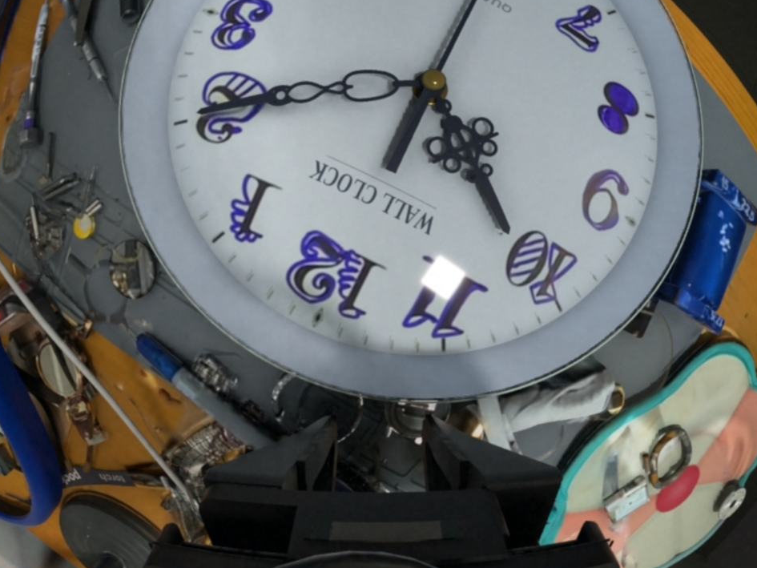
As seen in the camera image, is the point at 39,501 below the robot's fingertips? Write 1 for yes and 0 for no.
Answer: 1
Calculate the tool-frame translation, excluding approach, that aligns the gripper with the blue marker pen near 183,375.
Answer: left by 9.1 cm / up by 1.9 cm
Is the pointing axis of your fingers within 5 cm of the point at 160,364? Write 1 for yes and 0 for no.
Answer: 0
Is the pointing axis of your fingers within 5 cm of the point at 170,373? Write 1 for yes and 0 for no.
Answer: 0
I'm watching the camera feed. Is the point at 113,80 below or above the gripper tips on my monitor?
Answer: above
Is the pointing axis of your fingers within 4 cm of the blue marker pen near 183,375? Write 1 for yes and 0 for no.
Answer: 0
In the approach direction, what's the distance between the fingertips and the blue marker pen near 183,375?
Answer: 0.9 cm
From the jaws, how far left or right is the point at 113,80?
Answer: left by 13.2 cm
